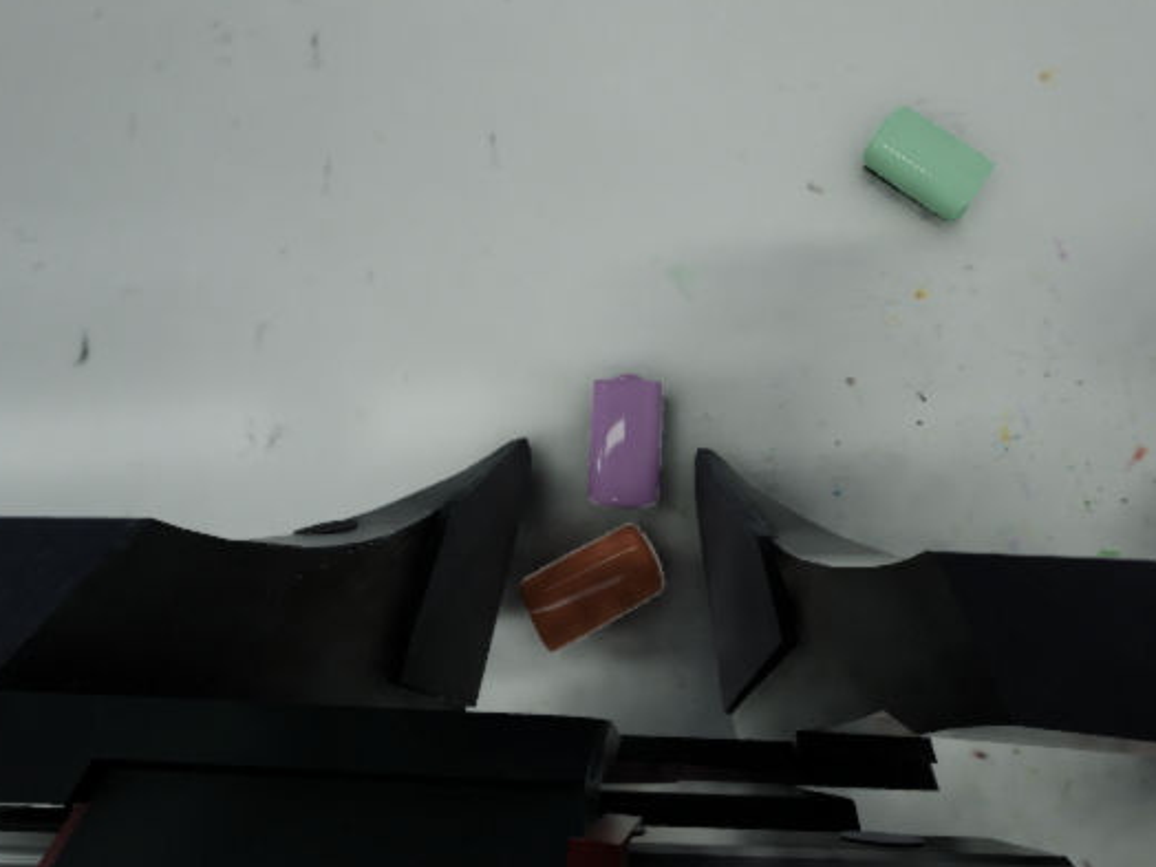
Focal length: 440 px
(1) How far does the purple pen cap seen at 618,402 extend at its longest? (Unit: meters) Tell me briefly.
Solution: Roughly 0.042 metres at its longest.
(2) How far does the orange pen cap seen at 609,576 extend at its longest? (Unit: meters) Tell me briefly.
Solution: Roughly 0.041 metres at its longest.
(3) How far does the green pen cap seen at 936,175 extend at its longest? (Unit: meters) Tell me briefly.
Solution: Roughly 0.041 metres at its longest.
